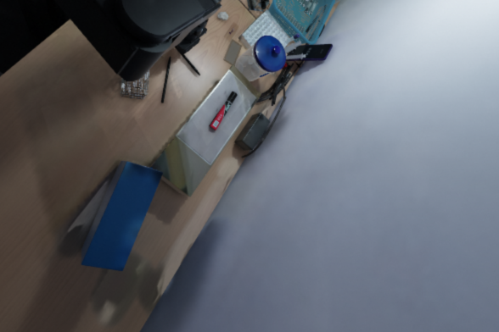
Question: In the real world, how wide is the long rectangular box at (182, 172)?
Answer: 13.3 cm.

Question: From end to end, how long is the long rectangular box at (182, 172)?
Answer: 39.5 cm.

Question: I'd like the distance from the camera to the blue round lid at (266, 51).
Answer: 78.5 cm.

